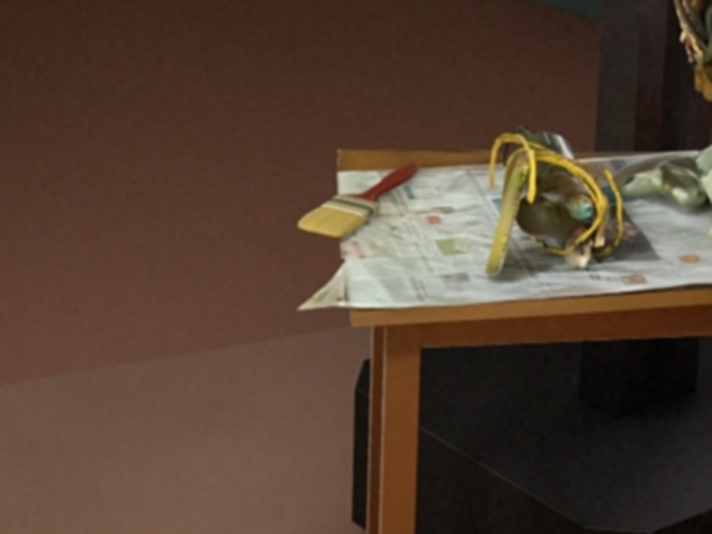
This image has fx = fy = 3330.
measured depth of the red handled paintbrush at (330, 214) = 3.76 m
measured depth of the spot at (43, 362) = 5.16 m
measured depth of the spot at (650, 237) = 3.75 m
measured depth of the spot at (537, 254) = 3.71 m
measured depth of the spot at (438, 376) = 4.59 m
